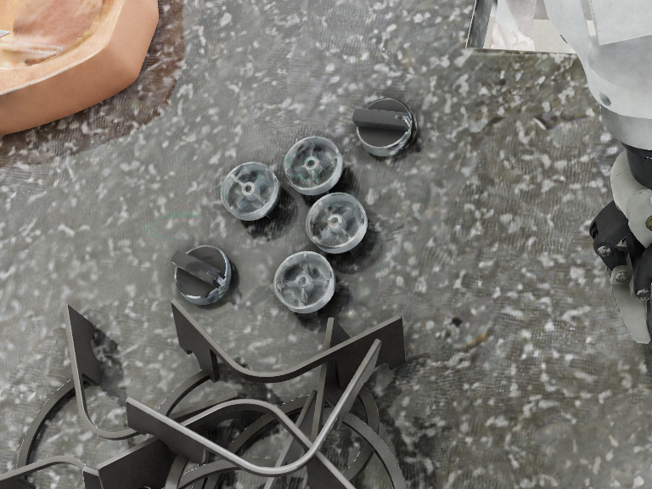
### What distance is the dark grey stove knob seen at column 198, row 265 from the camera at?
Depth: 103.2 cm.

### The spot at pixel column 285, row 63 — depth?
I'd estimate 110.7 cm.

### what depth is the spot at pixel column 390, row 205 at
The spot at pixel column 390, row 205 sits about 102.8 cm away.

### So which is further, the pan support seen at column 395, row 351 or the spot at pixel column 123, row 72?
The spot at pixel column 123, row 72.

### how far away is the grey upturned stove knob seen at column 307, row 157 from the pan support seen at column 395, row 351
roughly 16.8 cm

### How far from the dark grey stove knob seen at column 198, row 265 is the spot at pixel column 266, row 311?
Roughly 5.8 cm.

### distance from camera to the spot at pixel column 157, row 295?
Roughly 106.0 cm.

